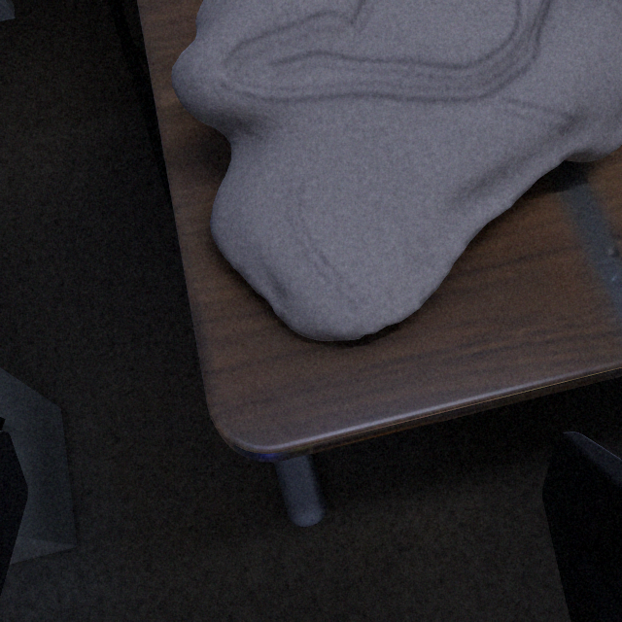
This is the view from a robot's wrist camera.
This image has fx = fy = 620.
The spot at pixel (303, 514) appears at a camera distance of 107.4 cm.
The spot at pixel (100, 287) sits 128.7 cm from the camera.
The spot at pixel (33, 31) is more remote from the camera than the spot at pixel (371, 4) by 129.4 cm.
From the spot at pixel (37, 213) to the spot at pixel (33, 31) it is 55.1 cm.
